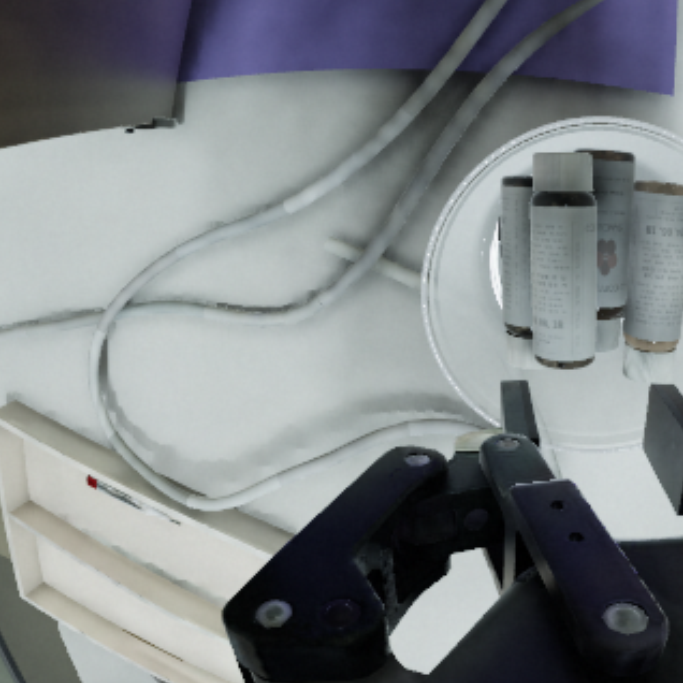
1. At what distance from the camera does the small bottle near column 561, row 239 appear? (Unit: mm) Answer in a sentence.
It's roughly 188 millimeters from the lens.
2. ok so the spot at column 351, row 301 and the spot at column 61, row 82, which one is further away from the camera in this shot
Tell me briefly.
The spot at column 351, row 301, by depth.
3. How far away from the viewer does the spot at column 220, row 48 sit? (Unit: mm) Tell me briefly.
Close to 275 millimeters.
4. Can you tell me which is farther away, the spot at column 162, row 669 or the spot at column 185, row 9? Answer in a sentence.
The spot at column 162, row 669, it's more distant.
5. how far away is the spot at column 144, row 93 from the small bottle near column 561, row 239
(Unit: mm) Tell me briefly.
Looks like 184 millimeters.
